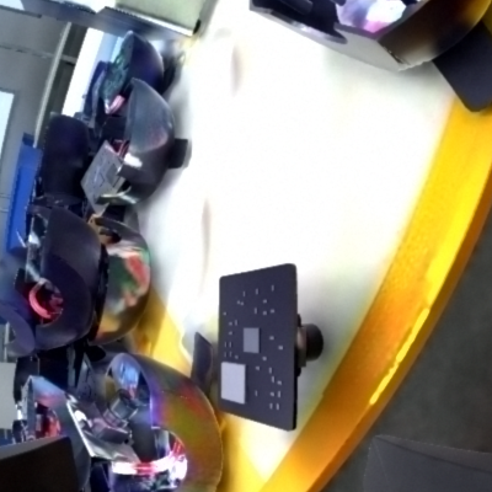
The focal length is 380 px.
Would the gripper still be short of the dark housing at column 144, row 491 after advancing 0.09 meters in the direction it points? yes
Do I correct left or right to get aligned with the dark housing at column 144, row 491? left
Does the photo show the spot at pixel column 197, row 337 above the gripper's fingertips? yes
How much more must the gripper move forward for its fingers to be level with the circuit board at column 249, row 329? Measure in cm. 6 centimeters
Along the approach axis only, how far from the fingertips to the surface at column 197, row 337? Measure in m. 0.13 meters
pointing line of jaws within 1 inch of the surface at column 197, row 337 yes
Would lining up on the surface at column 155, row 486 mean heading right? no
